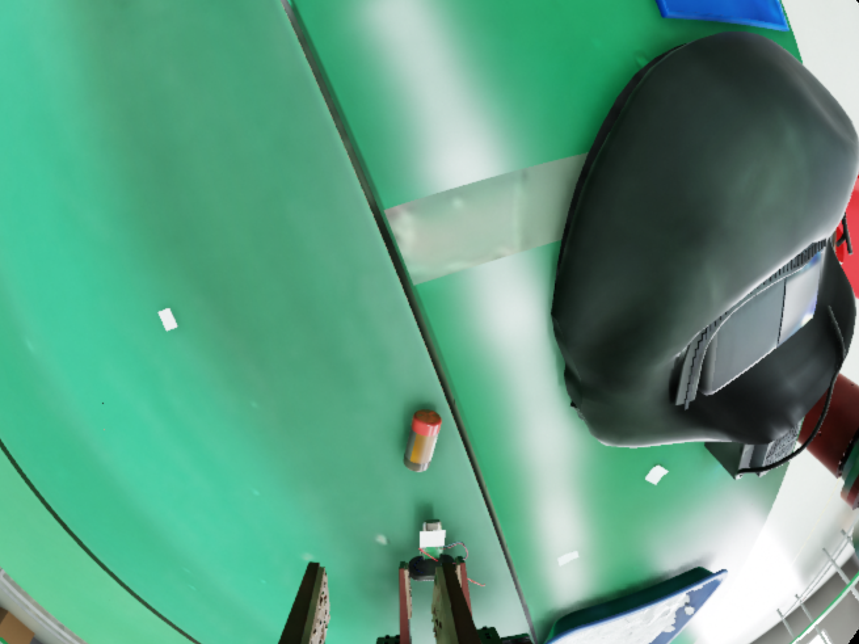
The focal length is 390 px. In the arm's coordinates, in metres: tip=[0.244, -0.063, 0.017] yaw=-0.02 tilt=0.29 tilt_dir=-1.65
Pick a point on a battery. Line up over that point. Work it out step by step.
Battery: at (420, 442)
Going straight down, the gripper lands at: (385, 410)
Gap right in the picture ≈ 0.019 m
Gap up in the picture ≈ -0.011 m
Picture right, in the arm's axes = (cos(yaw), sin(yaw)) = (cos(-0.02), sin(-0.02)) = (1.000, -0.020)
Picture up, in the arm's axes = (-sin(yaw), cos(yaw)) = (0.020, 1.000)
Move = gap right * picture right + gap up * picture up = 0.019 * (1.000, -0.020) + (-0.011) * (0.020, 1.000) = (0.019, -0.011) m
Goal = tip + move = (0.244, -0.063) + (0.019, -0.011) = (0.263, -0.074) m
Distance to move = sqrt(0.019^2 + (-0.011)^2) = 0.022 m
Lined up already (within 0.02 m)? 0.022 >= 0.02, so no
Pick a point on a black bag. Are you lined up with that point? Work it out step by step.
Black bag: at (659, 200)
Going straight down, the gripper lands at: (385, 410)
Gap right in the picture ≈ 0.112 m
Gap up in the picture ≈ 0.124 m
Picture right, in the arm's axes = (cos(yaw), sin(yaw)) = (cos(-0.02), sin(-0.02)) = (1.000, -0.020)
Picture up, in the arm's axes = (-sin(yaw), cos(yaw)) = (0.020, 1.000)
Move = gap right * picture right + gap up * picture up = 0.112 * (1.000, -0.020) + 0.124 * (0.020, 1.000) = (0.114, 0.122) m
Goal = tip + move = (0.244, -0.063) + (0.114, 0.122) = (0.358, 0.059) m
Distance to move = sqrt(0.114^2 + 0.122^2) = 0.167 m
Lined up (within 0.02 m)? 0.167 >= 0.02, so no
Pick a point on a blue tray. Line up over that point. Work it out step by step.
Blue tray: at (661, 593)
Going straight down, the gripper lands at: (385, 410)
Gap right in the picture ≈ 0.310 m
Gap up in the picture ≈ -0.261 m
Picture right, in the arm's axes = (cos(yaw), sin(yaw)) = (cos(-0.02), sin(-0.02)) = (1.000, -0.020)
Picture up, in the arm's axes = (-sin(yaw), cos(yaw)) = (0.020, 1.000)
Move = gap right * picture right + gap up * picture up = 0.310 * (1.000, -0.020) + (-0.261) * (0.020, 1.000) = (0.305, -0.267) m
Goal = tip + move = (0.244, -0.063) + (0.305, -0.267) = (0.549, -0.330) m
Distance to move = sqrt(0.305^2 + (-0.267)^2) = 0.405 m
Lined up already (within 0.02 m)? 0.405 >= 0.02, so no
